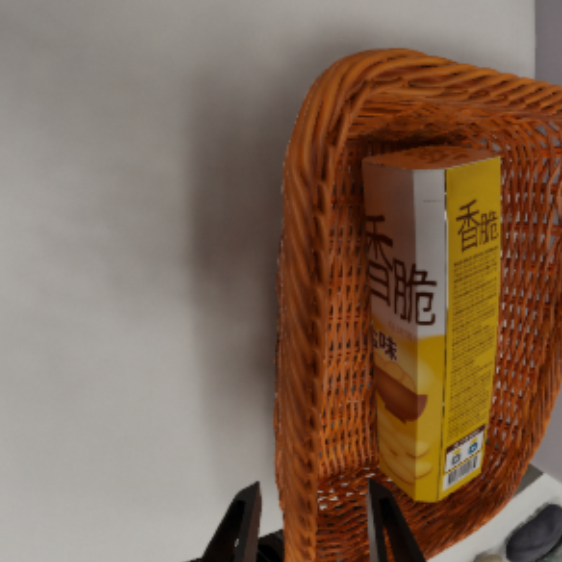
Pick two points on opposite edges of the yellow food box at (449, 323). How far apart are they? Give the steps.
Physical span ≈ 6.9 cm
Opposite edges: (371, 323), (498, 323)
Span in pixels = 498 − 371 = 127 px
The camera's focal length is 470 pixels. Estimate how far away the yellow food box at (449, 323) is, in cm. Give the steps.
Distance from the camera = focal length × physical span / span in pixels = 470 × 6.9 / 127 = 25.5 cm
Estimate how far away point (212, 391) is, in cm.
24.0
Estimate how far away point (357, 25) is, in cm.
23.5
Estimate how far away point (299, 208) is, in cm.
14.0
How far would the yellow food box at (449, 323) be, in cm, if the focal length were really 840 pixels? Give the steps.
Distance from the camera = focal length × physical span / span in pixels = 840 × 6.9 / 127 = 45.6 cm
